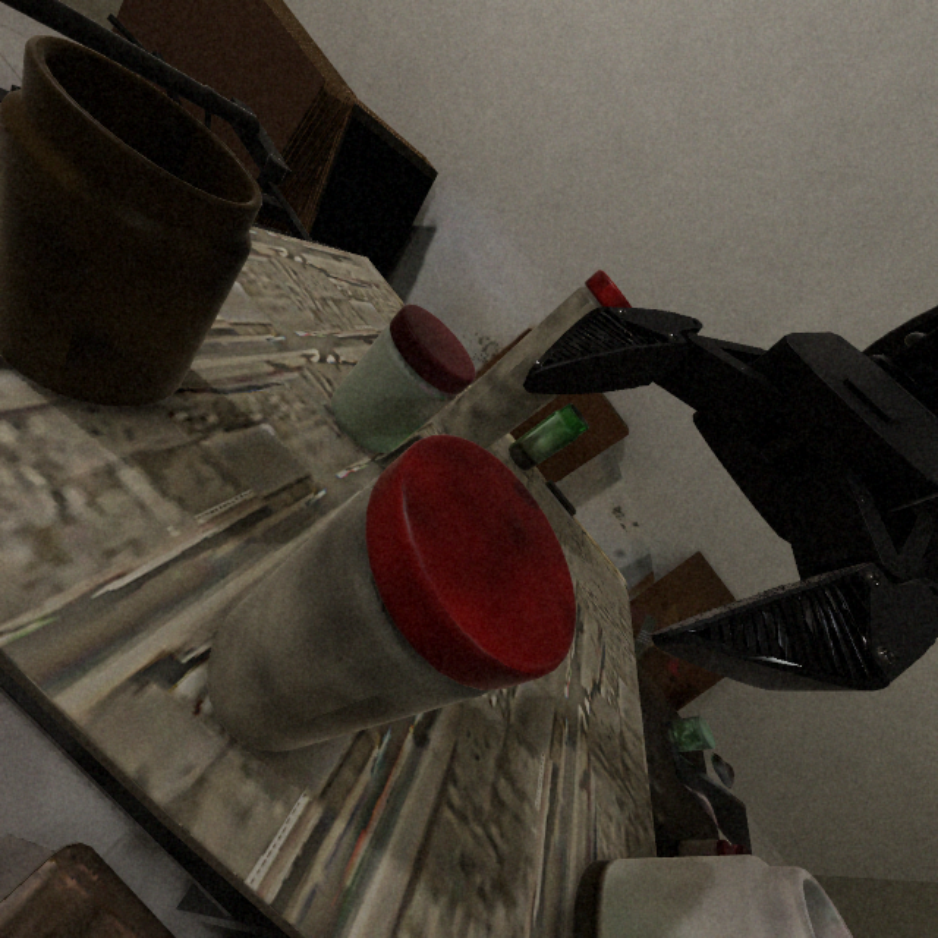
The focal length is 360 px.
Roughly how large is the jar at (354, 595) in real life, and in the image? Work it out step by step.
Actual span ~ 17.3 cm
Edges: (215, 637), (555, 535)
Apparent span = sqrt((555 - 215)**2 + (637 - 535)**2) = 355 px
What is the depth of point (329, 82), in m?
1.031
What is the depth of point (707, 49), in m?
1.212
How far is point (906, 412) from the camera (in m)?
0.141
